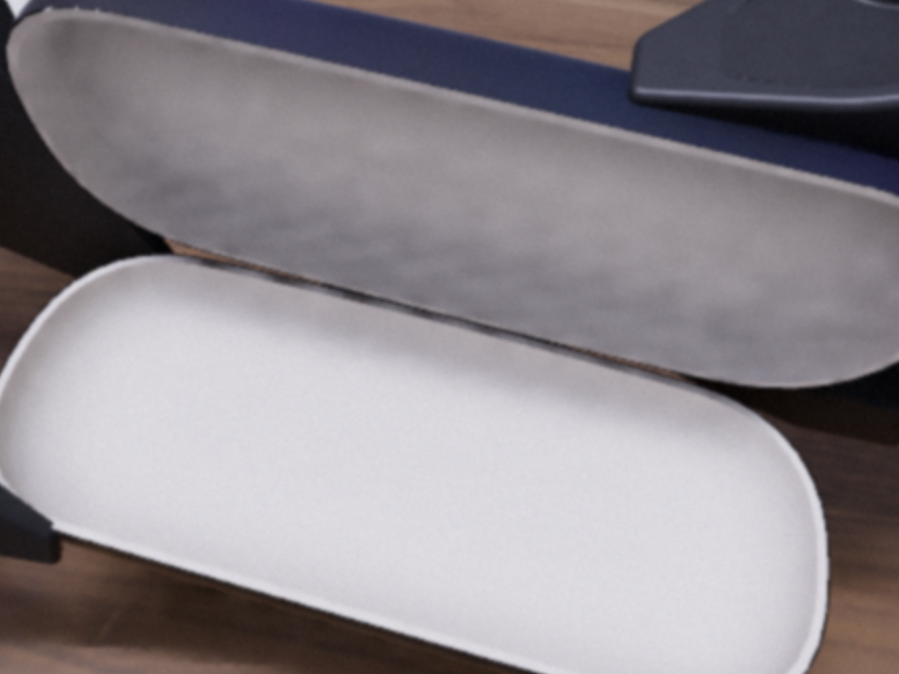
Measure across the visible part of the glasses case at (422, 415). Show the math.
True size: about 9.9 cm
Endpoints: (362, 632), (526, 47)
Size in the image = sqrt((526 - 362)^2 + (632 - 47)^2) = 608 px
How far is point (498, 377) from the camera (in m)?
0.190
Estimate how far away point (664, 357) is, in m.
0.178
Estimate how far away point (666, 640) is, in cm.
16.6
